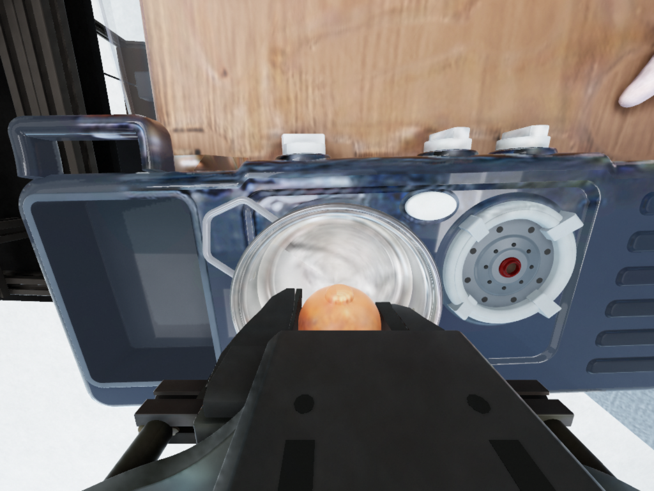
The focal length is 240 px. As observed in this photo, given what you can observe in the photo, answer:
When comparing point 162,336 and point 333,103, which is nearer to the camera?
point 333,103

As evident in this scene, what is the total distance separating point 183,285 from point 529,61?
293 millimetres

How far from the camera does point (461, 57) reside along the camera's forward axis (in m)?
0.158

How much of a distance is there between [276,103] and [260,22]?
46mm

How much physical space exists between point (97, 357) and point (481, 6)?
353mm

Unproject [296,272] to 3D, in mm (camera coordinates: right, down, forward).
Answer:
(-18, 16, 141)

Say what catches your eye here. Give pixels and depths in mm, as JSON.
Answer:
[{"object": "white stove button", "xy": [415, 204], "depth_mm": 140}]

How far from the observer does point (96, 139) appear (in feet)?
0.466

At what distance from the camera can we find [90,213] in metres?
0.169

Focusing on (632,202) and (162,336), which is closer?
(632,202)

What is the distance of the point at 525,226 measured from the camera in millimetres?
147

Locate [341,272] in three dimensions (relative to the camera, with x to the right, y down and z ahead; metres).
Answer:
(0.009, 0.016, 0.141)

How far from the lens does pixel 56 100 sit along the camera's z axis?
0.193 m

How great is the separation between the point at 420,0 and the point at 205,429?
0.756 ft

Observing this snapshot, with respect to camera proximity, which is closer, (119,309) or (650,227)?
(650,227)

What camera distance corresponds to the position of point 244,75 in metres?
0.159

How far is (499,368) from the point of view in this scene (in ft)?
0.575

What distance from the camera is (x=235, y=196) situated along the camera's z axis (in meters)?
0.138
